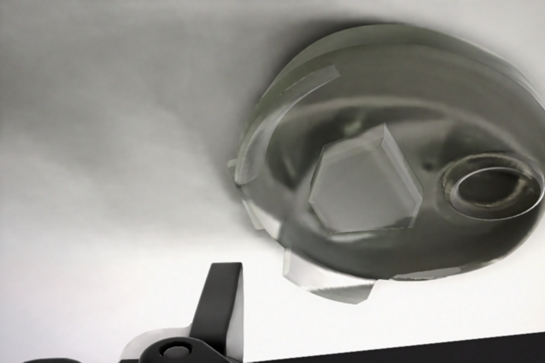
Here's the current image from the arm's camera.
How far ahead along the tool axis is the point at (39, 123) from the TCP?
about 4.7 centimeters
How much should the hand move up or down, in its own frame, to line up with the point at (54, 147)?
up by 2.4 centimeters
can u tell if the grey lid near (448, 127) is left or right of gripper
right
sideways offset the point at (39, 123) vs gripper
left by 10.9 centimeters
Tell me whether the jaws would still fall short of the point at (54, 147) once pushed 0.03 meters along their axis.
yes
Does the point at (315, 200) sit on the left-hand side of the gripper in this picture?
yes
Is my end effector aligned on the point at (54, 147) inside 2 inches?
no
